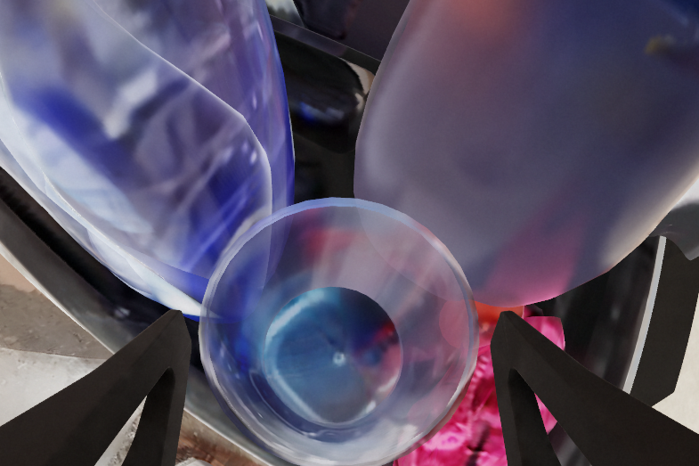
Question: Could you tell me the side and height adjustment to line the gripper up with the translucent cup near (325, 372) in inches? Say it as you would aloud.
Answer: left: zero inches; down: two inches

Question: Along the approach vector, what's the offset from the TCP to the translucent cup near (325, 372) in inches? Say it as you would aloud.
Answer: one inch

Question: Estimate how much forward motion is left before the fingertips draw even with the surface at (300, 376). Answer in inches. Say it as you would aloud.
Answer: one inch

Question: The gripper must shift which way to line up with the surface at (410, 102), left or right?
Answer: right

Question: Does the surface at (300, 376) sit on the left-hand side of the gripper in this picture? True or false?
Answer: true

